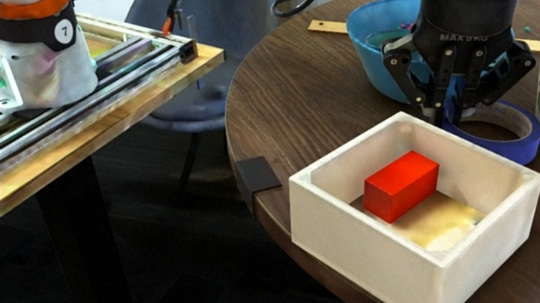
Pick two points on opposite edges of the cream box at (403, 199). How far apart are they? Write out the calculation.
True size ≈ 14.8 cm
Edges: (331, 152), (501, 263)
Size in pixels = √((501 - 331)² + (263 - 152)²) = 203 px
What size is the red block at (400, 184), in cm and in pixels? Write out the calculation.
True size ≈ 6.8 cm
Edges: (366, 209), (434, 161)
Size in pixels = √((434 - 366)² + (209 - 161)²) = 83 px
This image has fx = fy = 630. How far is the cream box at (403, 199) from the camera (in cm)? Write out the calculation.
Depth = focal length · true size / size in pixels = 630 · 14.8 / 203 = 45.9 cm
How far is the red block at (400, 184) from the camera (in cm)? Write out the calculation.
Depth = focal length · true size / size in pixels = 630 · 6.8 / 83 = 51.6 cm
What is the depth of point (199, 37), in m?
2.111
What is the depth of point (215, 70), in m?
1.965
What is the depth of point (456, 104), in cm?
56.2
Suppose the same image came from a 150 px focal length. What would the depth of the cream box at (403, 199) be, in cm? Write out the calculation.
Depth = focal length · true size / size in pixels = 150 · 14.8 / 203 = 10.9 cm
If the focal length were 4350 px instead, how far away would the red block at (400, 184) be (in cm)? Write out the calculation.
Depth = focal length · true size / size in pixels = 4350 · 6.8 / 83 = 356.4 cm
